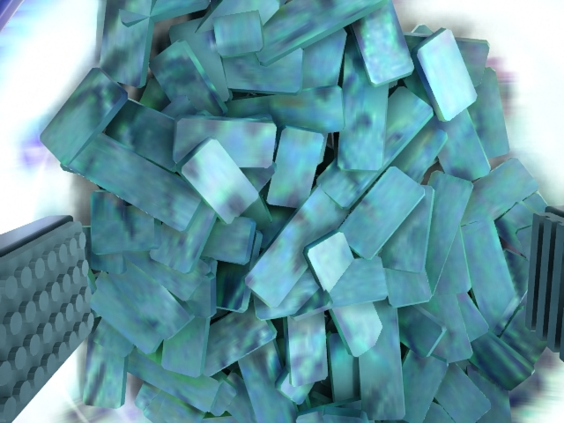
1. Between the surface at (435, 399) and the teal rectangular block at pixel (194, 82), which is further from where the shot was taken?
The surface at (435, 399)
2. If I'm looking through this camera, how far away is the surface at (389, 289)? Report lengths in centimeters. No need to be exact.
14 centimeters
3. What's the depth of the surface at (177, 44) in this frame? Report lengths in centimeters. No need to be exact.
13 centimeters
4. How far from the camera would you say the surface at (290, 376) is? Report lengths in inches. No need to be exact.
6 inches
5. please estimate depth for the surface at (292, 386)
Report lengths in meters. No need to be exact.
0.14 meters
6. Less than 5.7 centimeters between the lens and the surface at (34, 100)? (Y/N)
N
